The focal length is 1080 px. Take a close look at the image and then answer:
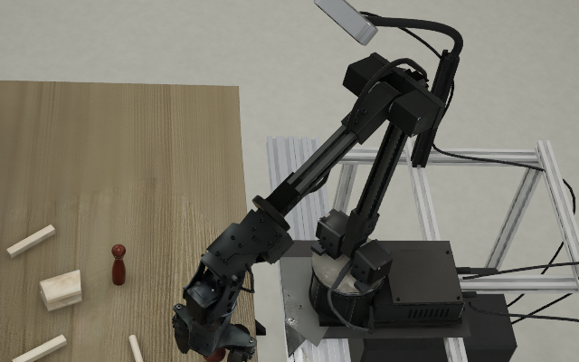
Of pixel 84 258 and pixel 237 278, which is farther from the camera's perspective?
pixel 84 258

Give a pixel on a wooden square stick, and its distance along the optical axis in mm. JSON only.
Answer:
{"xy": [35, 354], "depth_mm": 1325}

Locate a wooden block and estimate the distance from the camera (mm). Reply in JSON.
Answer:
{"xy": [63, 284], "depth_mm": 1371}

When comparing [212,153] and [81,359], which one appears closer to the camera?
[81,359]

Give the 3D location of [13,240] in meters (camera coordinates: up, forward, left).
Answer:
(-0.079, 1.444, 0.368)

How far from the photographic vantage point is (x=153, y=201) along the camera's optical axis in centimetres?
151.5

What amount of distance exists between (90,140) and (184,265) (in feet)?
0.848

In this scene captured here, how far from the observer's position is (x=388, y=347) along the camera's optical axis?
1.700 m

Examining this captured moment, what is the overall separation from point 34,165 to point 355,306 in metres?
0.503

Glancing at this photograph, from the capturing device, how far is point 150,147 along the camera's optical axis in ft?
5.186

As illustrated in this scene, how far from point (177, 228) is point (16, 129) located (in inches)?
11.46

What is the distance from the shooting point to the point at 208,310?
3.701 ft

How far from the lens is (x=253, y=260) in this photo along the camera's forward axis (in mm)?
1126

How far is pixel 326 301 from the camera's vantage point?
4.545ft

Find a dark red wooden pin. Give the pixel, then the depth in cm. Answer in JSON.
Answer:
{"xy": [117, 280], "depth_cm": 140.5}

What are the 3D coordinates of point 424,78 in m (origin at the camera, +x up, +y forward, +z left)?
(0.112, 1.187, -0.148)

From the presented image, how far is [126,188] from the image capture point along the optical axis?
152.5 centimetres

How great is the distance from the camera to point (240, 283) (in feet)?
3.699

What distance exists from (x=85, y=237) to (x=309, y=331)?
32.9cm

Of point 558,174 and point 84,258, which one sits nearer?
point 84,258
